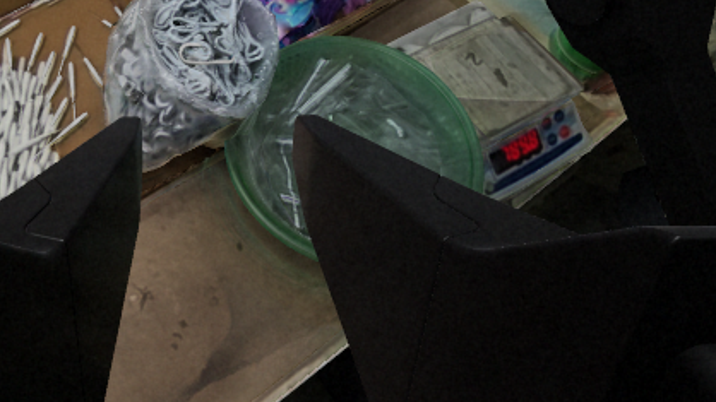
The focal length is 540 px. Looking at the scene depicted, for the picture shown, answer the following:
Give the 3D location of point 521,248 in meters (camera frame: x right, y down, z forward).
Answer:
(0.012, 0.003, 0.056)

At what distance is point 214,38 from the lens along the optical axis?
1.674ft

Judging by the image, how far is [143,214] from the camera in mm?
605

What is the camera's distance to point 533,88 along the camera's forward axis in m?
0.724

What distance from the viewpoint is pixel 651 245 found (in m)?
0.045

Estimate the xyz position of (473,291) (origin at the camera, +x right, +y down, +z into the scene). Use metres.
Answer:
(0.009, 0.008, 0.063)

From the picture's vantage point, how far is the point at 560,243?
0.169ft

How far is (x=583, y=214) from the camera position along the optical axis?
5.417 ft

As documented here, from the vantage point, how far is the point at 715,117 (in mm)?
429

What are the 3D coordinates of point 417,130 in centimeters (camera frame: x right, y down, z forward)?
(5.1, -8.3, 64.8)

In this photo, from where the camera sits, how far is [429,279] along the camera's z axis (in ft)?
0.228

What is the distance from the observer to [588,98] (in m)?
0.847
